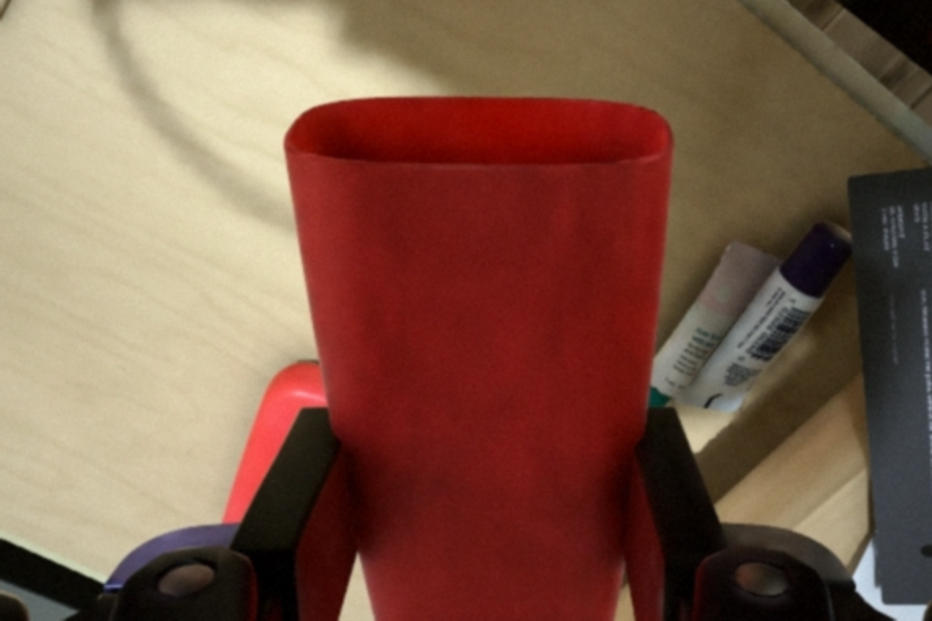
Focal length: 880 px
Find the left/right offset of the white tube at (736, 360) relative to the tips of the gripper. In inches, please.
3.1 inches to the right
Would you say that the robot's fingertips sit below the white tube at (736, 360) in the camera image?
Yes
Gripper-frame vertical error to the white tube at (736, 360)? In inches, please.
2.1 inches down
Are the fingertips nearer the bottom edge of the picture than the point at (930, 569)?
No
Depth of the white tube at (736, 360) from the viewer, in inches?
Approx. 11.9 inches
